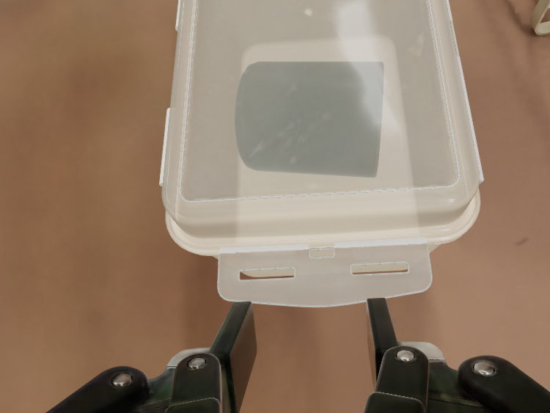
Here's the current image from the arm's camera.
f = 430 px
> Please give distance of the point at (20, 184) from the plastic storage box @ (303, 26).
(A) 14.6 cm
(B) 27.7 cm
B
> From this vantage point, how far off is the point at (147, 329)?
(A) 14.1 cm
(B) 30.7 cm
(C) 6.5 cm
B
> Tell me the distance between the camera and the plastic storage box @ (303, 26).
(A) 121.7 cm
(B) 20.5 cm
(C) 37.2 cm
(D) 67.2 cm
B
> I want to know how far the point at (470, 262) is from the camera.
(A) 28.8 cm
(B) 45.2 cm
A
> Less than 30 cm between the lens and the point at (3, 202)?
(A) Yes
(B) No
B
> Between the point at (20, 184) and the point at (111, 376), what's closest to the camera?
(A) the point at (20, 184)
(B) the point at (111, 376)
B
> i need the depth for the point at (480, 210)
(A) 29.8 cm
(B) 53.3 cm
A
